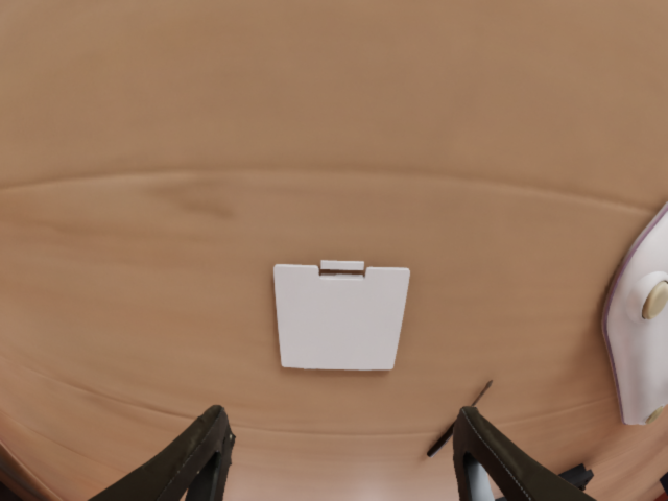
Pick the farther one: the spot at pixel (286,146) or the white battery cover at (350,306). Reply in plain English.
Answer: Of the spot at pixel (286,146) and the white battery cover at (350,306), the one farther from the camera is the white battery cover at (350,306).
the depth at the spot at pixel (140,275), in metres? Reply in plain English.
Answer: The camera sees the spot at pixel (140,275) at a depth of 0.140 m.
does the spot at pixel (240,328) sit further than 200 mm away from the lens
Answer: no
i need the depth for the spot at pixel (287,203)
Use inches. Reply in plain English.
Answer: Seen from the camera, the spot at pixel (287,203) lies at a depth of 4.9 in.
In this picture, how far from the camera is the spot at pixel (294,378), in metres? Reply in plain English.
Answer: The range from the camera to the spot at pixel (294,378) is 0.166 m.
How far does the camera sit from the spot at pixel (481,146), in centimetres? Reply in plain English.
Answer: Measured from the camera, the spot at pixel (481,146) is 11.4 cm away.
